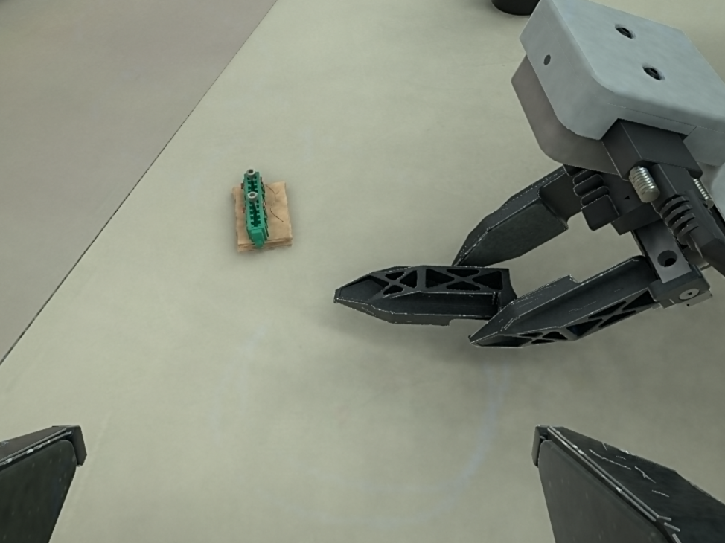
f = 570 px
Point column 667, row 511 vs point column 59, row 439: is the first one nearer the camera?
Yes.

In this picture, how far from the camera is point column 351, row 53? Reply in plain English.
Around 436 mm.

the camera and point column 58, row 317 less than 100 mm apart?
No.

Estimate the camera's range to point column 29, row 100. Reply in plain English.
Roughly 422 mm from the viewpoint.

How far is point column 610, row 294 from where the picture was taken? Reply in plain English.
Somewhere near 206 mm.

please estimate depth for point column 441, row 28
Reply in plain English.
Looks like 450 mm.

